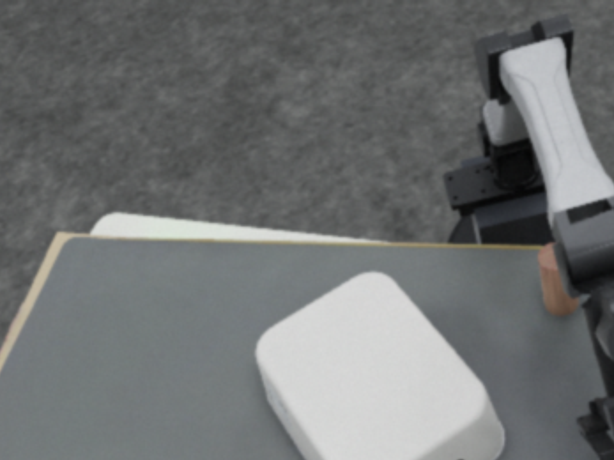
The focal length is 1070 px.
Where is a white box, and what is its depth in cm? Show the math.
Position in the image: (372, 365)
Endpoints: (299, 450), (452, 348)
Size in pixels = sqrt((452 - 299)^2 + (450 - 348)^2) = 184 px
True size ≈ 22.0 cm
Distance from the camera = focal length * true size / size in pixels = 1070 * 22.0 / 184 = 127.9 cm
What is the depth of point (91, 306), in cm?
150.1
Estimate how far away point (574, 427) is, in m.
1.24
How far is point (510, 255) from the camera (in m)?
1.43
